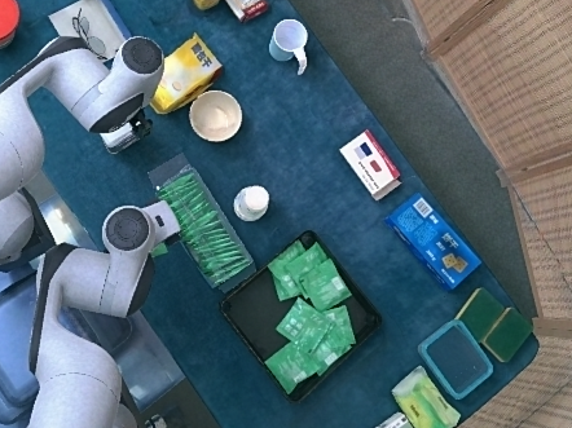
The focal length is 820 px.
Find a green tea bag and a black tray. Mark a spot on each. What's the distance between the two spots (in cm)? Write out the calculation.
Green tea bag: pixel (306, 330), depth ≈ 180.5 cm
Black tray: pixel (259, 313), depth ≈ 181.1 cm
Gap in the image plane ≈ 10.9 cm
Depth gap = 181.1 − 180.5 = 0.6 cm
Distance = √(gap in the image plane² + depth gap²) = √(10.9² + 0.6²) = 10.9 cm
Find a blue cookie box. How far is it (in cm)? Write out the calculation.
Pixel: (409, 219)
Edges: (401, 205), (464, 277)
Apparent span = √((464 − 401)² + (277 − 205)²) = 96 px
Actual span ≈ 21.6 cm
Distance = focal length × actual span ÷ apparent span = 820 × 21.6 ÷ 96 = 184.5 cm
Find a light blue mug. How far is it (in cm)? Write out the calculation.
Pixel: (282, 36)
Edges: (269, 47), (302, 47)
Apparent span = 302 − 269 = 33 px
Actual span ≈ 7.8 cm
Distance = focal length × actual span ÷ apparent span = 820 × 7.8 ÷ 33 = 193.8 cm
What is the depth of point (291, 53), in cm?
189.3
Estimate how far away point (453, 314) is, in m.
1.886
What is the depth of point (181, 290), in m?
1.797
